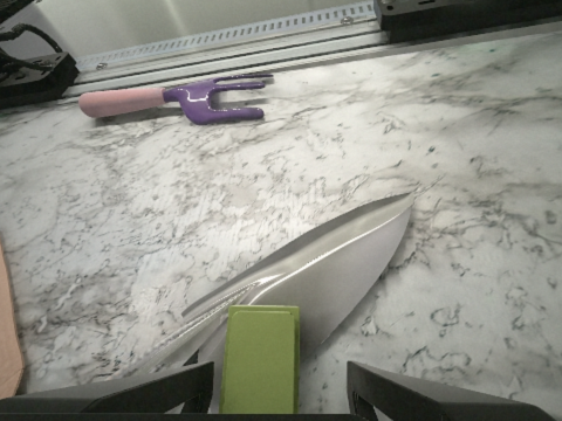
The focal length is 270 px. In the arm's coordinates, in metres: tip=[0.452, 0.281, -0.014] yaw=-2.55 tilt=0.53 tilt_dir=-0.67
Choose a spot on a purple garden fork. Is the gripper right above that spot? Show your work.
Purple garden fork: at (197, 99)
Spot straight below the gripper: (291, 379)
Error right in the image: about -0.093 m
Error up in the image: about 0.230 m
Image right, in the arm's axes = (cos(yaw), sin(yaw)) = (cos(-2.55), sin(-2.55)) = (-0.830, -0.558)
Image up, in the arm's axes = (-sin(yaw), cos(yaw)) = (0.558, -0.830)
Move = error right * image right + error up * image up = -0.093 * (-0.830, -0.558) + 0.230 * (0.558, -0.830) = (0.206, -0.139) m
Target = tip + move = (0.452, 0.281) + (0.206, -0.139) = (0.658, 0.142) m
Distance to move = sqrt(0.206^2 + (-0.139)^2) = 0.249 m
Lined up (within 0.02 m)? 0.249 >= 0.02, so no
